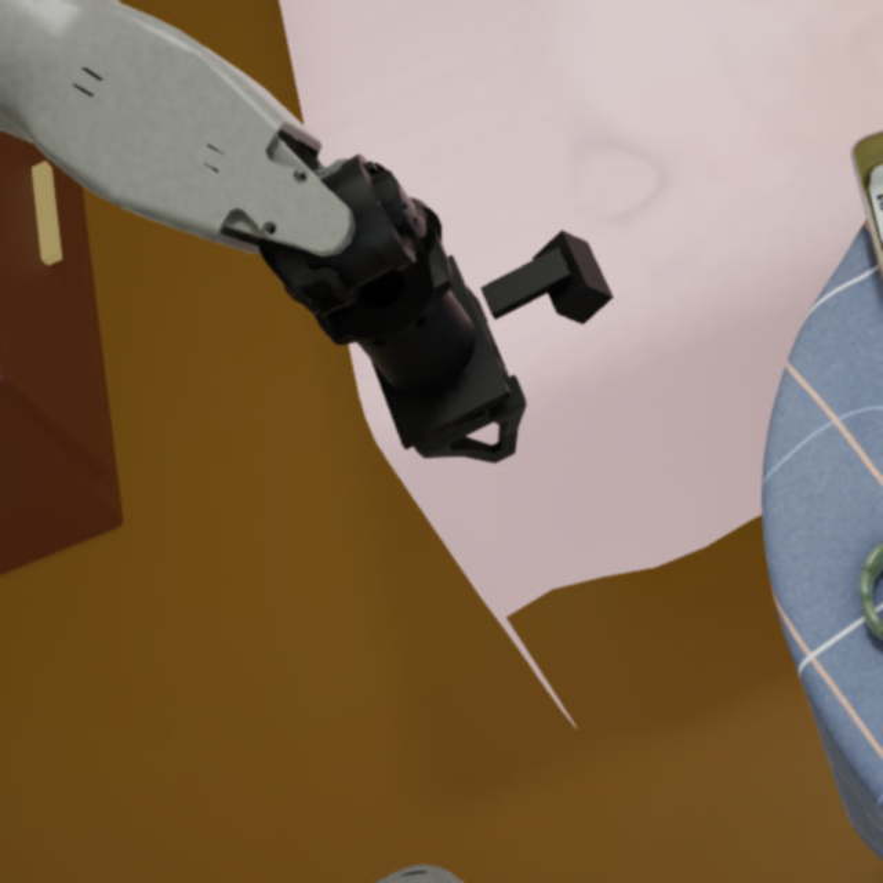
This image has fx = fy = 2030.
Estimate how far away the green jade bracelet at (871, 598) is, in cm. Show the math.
True size ≈ 4.5 cm
Edge pixels: (871, 551), (871, 630)
Apparent size = 630 - 551 = 79 px
Distance = focal length · true size / apparent size = 2030 · 4.5 / 79 = 115.6 cm
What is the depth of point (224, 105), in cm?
98.8
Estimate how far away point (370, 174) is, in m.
1.02
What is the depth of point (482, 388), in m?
1.10
